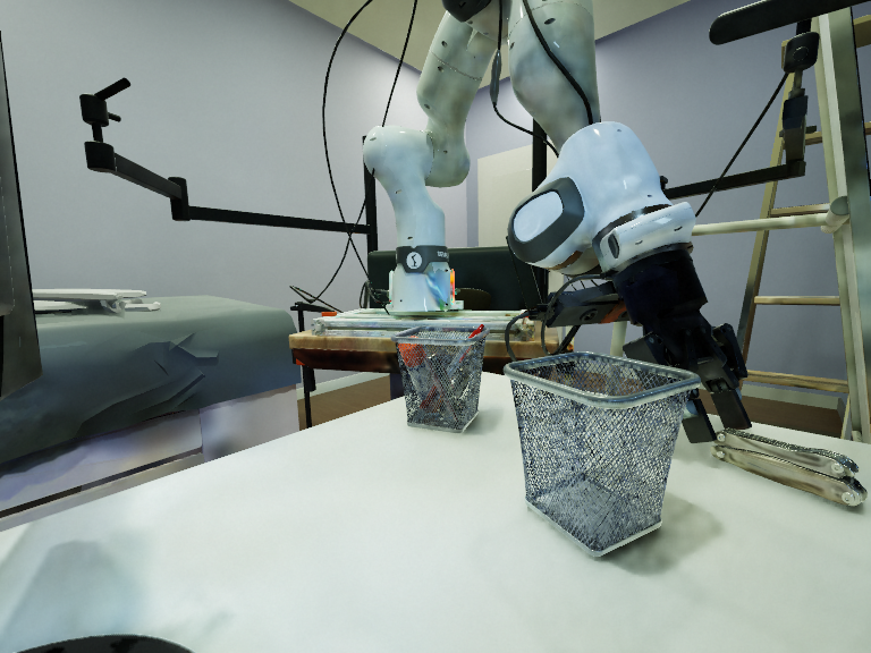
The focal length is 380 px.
In this picture, how far from the camera is the grey mesh organiser at (x=429, y=424), in cm? Roughly is fine.
Answer:
45 centimetres.
Quick one: is the grey mesh organiser at (x=429, y=424) under 15 centimetres wide?
Answer:
Yes.
